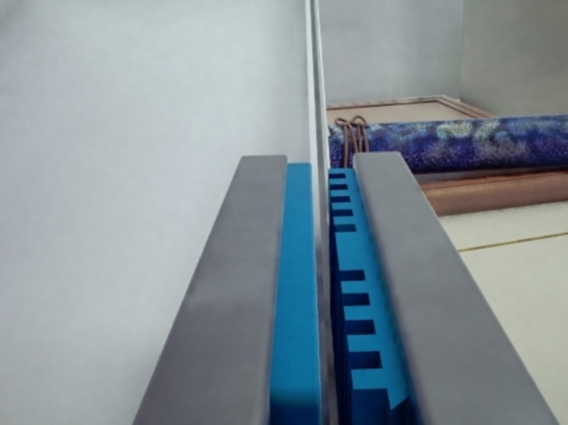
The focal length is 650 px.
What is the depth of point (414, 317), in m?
0.044
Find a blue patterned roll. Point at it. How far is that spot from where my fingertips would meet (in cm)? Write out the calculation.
Where the fingertips would meet: pixel (321, 238), depth ≈ 8.5 cm
Blue patterned roll: pixel (515, 147), depth ≈ 44.0 cm
Ahead = object depth - fingertip depth = 44.0 - 8.5 = 35.5 cm
Right of the fingertips ≈ 13.8 cm
Down from the fingertips ≈ -5.2 cm
Straight-line distance = √(ahead² + right² + down²) = √(35.5² + 13.8² + (-5.2)²) = 38.4 cm
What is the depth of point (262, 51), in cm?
16.1
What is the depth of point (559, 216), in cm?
43.4
